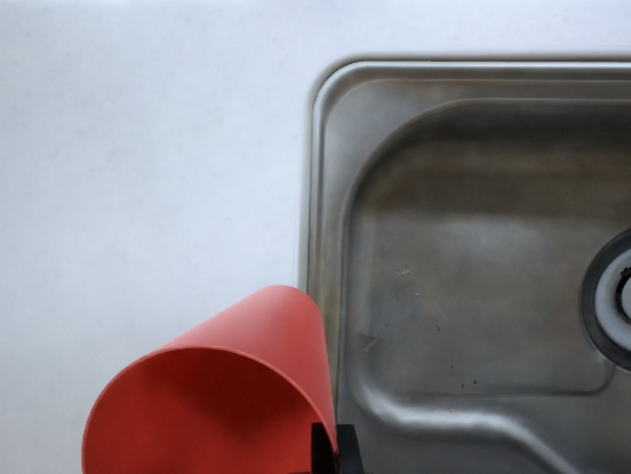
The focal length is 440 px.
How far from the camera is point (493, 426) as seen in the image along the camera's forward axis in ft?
1.777

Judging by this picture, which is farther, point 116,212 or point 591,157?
point 591,157

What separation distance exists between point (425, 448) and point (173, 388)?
1.308ft

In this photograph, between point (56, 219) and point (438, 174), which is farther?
point (438, 174)

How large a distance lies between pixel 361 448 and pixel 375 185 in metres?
0.286

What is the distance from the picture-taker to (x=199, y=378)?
0.769 ft

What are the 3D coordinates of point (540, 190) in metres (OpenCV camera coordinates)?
(0.261, -0.054, 0.520)

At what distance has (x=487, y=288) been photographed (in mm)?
537

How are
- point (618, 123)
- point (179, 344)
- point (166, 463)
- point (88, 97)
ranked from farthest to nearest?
point (618, 123) → point (88, 97) → point (166, 463) → point (179, 344)

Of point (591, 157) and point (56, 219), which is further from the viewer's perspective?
point (591, 157)

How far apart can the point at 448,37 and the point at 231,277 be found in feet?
0.801

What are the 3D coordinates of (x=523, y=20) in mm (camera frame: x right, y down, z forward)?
(149, -155, 320)

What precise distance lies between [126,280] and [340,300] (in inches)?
7.00

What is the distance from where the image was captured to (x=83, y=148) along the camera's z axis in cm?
34.8

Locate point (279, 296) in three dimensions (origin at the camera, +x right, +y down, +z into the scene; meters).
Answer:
(-0.020, 0.033, 0.245)

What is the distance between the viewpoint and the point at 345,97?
344mm

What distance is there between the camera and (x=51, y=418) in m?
0.374

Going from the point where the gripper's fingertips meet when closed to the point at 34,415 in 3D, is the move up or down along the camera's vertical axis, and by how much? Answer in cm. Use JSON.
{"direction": "down", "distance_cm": 7.7}

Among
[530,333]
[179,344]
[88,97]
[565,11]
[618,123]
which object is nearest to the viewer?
[179,344]

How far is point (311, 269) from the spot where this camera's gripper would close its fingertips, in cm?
19.9

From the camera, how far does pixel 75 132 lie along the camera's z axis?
1.139ft

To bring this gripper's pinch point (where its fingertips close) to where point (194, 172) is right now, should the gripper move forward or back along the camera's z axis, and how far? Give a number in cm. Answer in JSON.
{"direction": "forward", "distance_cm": 18.4}

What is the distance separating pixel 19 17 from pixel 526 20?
0.385 metres

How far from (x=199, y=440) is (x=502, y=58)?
1.053ft

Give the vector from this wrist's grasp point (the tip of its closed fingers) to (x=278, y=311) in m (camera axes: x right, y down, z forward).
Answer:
(-0.024, -0.042, 0.049)

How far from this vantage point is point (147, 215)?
35.1 cm

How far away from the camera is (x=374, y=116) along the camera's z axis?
0.349 meters
